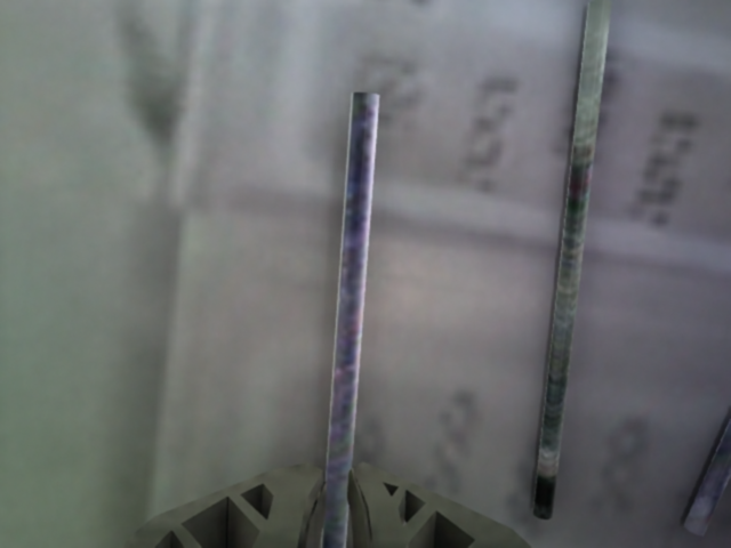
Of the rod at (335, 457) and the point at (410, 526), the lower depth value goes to the point at (410, 526).
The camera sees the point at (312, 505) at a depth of 4.1 in.
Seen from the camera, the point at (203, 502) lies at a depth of 3.7 in.
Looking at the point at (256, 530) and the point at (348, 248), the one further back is the point at (348, 248).
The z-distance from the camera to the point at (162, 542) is 3.1 in.
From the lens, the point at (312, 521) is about 3.8 in away.
